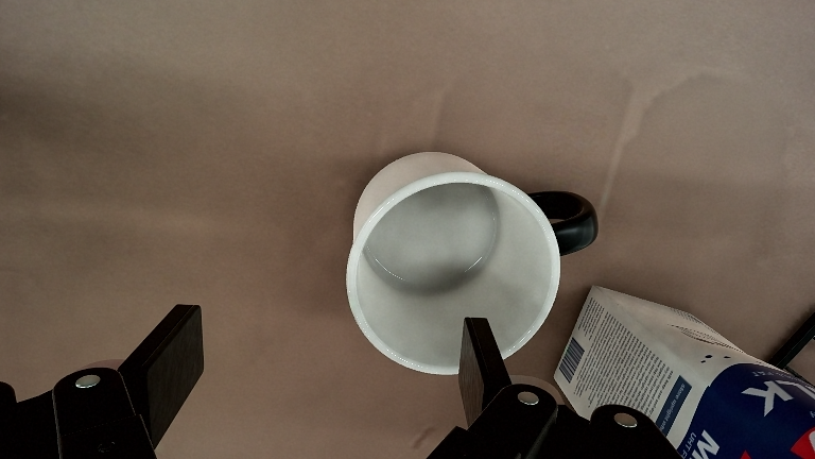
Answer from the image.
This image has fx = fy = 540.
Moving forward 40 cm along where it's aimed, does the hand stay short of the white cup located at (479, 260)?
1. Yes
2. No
2
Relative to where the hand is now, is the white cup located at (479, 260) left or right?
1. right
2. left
1
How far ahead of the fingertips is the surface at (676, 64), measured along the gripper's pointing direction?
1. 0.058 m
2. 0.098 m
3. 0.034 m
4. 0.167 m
4
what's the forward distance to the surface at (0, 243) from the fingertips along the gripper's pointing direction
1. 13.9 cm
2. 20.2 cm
1
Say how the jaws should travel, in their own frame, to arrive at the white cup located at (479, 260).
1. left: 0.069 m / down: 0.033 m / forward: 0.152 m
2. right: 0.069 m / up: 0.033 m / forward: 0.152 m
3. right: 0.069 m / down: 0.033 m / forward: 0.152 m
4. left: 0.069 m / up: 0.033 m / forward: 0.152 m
3
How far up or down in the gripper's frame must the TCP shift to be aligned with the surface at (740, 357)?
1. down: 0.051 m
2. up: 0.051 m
1
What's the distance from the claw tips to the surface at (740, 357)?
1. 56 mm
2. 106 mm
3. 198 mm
3
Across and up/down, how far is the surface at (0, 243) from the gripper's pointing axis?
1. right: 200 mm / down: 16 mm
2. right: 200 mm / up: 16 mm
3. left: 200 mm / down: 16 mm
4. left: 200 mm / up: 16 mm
3
